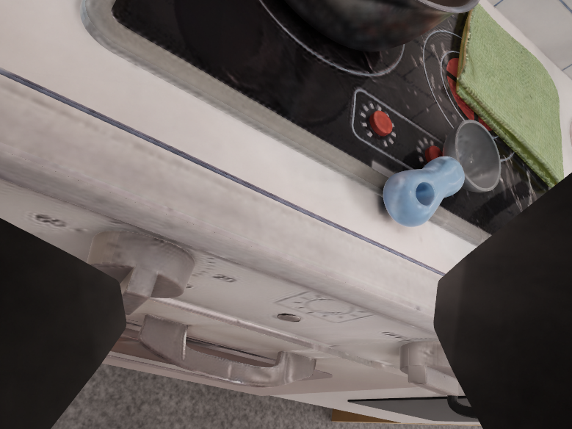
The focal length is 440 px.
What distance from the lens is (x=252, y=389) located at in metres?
0.535

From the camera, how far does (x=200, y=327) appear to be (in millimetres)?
282

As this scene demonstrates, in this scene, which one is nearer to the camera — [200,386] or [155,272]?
[155,272]

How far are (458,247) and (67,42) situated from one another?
18.3 centimetres

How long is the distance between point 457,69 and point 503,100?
3.5 centimetres

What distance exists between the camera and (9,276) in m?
0.064

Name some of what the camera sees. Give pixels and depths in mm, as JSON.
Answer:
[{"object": "toy oven door", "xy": [241, 350], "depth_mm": 331}, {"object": "green towel", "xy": [487, 53], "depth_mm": 281}]

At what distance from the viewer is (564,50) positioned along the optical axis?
372mm

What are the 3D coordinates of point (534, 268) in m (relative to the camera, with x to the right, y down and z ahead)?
(0.031, 0.007, 0.052)

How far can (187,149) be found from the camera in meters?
0.149

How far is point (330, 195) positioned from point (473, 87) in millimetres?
138

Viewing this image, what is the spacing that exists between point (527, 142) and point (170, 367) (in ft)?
1.293

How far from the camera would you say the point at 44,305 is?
71mm

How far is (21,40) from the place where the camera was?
0.132 m

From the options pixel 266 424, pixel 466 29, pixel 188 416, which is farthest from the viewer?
pixel 266 424

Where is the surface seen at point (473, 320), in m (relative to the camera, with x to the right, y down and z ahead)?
(0.031, 0.018, 0.071)

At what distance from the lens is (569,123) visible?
357 mm

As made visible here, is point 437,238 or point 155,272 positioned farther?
point 437,238
